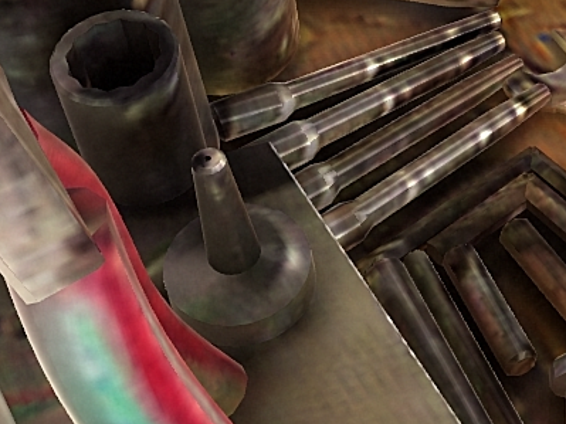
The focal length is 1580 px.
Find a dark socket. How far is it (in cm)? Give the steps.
Pixel: (142, 115)
Opposite edges: (99, 14), (162, 202)
Size in the image = √((162 - 99)² + (202 - 14)²) = 198 px
Physical size ≈ 3.2 cm
Distance from the camera = focal length · physical size / size in the image = 1580 · 3.2 / 198 = 25.5 cm
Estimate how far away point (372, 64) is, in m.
0.331
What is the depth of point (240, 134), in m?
0.324
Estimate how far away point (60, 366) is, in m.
0.148
